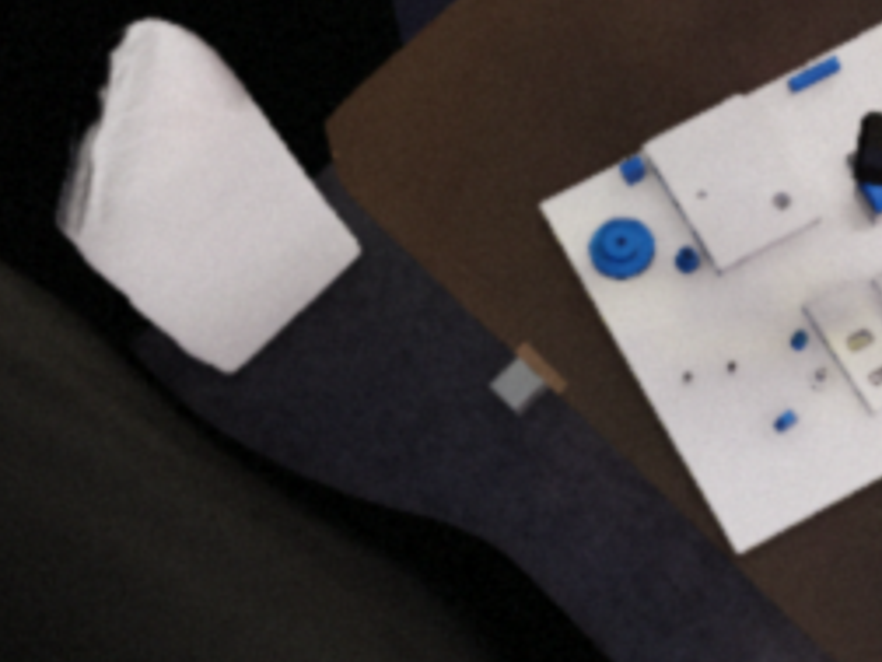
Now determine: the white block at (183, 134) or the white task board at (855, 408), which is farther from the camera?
The white block
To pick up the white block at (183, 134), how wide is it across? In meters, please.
0.35 metres
